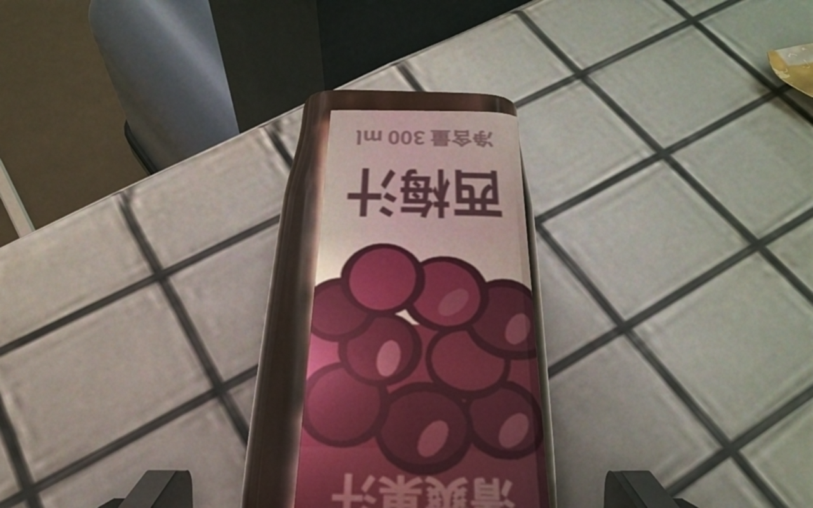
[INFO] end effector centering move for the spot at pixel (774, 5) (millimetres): right 129; up 115
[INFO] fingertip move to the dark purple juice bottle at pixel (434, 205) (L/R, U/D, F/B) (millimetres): right 7; up 55; forward 20
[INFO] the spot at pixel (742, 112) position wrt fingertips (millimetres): right 106; up 77; forward 111
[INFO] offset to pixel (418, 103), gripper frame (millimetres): right 5; up 76; forward 41
